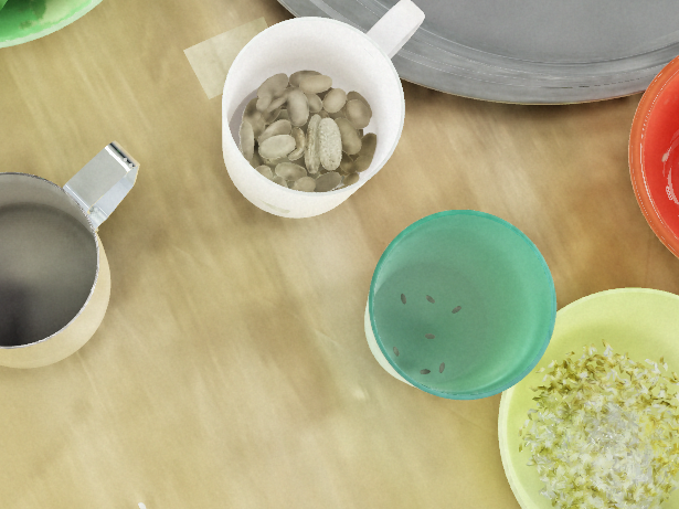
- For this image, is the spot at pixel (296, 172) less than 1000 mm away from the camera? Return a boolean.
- True
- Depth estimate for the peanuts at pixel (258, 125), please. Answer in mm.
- Approximately 673 mm.
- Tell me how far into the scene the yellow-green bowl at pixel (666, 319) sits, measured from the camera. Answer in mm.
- Approximately 690 mm.
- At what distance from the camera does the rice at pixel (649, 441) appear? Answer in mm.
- Approximately 702 mm.
